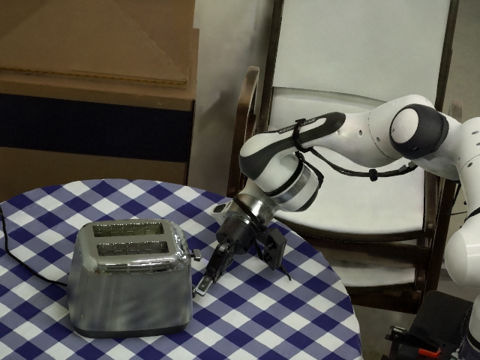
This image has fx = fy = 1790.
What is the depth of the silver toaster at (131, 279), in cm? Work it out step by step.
Physical size ≈ 24.7 cm
Endpoints: (68, 279), (191, 279)
Apparent size = 191 − 68 = 123 px
Distance from the camera = focal length × physical size ÷ apparent size = 1790 × 24.7 ÷ 123 = 359.5 cm
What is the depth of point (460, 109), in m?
4.25
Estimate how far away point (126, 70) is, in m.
4.20
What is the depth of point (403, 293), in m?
4.34
